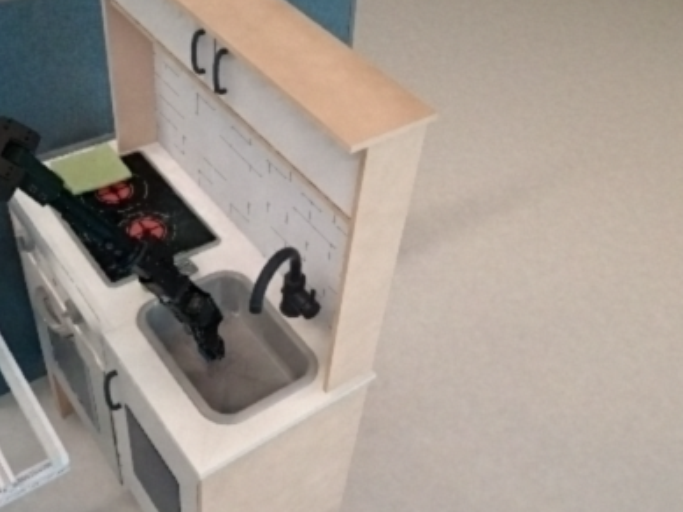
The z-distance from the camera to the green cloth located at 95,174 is 4.2 ft.
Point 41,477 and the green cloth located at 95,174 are 1.7 ft apart.
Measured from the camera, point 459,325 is 6.8 ft away.
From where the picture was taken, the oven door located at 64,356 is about 4.6 ft away.
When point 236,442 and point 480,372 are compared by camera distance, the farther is point 480,372.
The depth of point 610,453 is 6.1 ft.
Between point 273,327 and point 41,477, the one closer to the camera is point 41,477.
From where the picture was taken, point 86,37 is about 4.6 ft away.
